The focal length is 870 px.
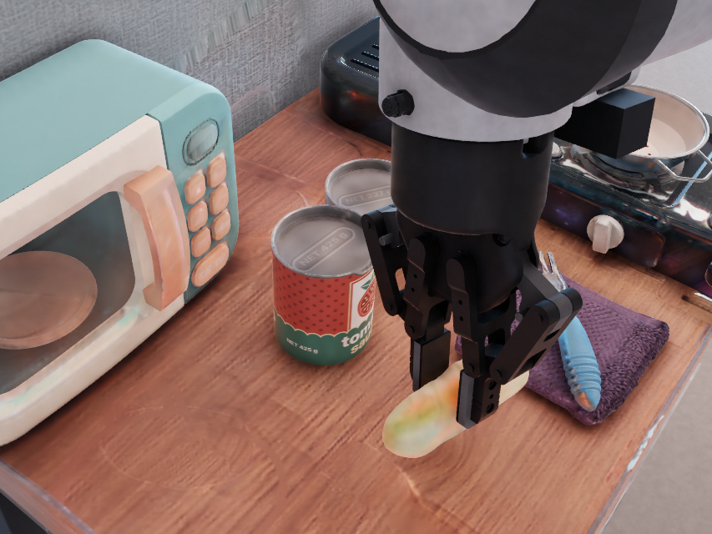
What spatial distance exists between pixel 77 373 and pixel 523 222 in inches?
11.24

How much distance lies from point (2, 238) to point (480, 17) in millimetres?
296

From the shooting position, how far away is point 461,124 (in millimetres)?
359

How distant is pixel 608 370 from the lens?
547 millimetres

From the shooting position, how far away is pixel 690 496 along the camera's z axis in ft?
4.366

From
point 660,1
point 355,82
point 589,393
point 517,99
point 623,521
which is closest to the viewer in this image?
point 660,1

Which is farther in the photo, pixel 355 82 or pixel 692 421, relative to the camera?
pixel 692 421

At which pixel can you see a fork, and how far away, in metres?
(588, 380), 0.528 metres

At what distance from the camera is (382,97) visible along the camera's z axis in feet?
1.266

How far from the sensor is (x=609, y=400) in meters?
0.531

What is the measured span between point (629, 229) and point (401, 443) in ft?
0.879

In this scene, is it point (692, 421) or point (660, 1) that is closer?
point (660, 1)

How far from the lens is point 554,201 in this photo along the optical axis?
65.0cm

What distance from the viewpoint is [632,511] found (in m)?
1.307

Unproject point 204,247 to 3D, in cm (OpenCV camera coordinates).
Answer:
(-10.0, -1.3, 57.2)

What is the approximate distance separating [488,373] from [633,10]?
26.2 cm

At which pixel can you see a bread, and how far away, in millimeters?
[417,432], 458 millimeters

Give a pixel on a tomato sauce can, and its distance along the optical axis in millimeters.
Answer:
[337,260], 523 millimeters

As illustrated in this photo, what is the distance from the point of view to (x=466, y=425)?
468 mm

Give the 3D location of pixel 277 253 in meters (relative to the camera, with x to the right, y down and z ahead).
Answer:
(-0.048, -0.008, 0.525)
